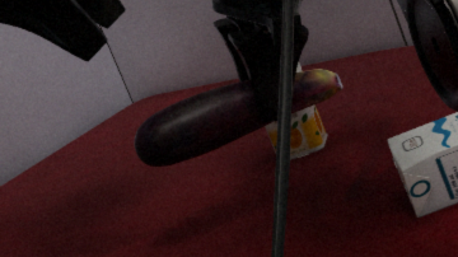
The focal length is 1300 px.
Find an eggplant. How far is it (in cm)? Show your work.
Location: (172, 125)
Opposite edges: (135, 150), (255, 102)
Apparent size = √((255 − 135)² + (150 − 102)²) = 129 px
Physical size ≈ 9.3 cm
Distance from the camera = focal length × physical size ÷ apparent size = 1300 × 9.3 ÷ 129 = 93.7 cm
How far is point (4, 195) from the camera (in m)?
1.358
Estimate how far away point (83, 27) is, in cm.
91.0
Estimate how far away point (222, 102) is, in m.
0.956
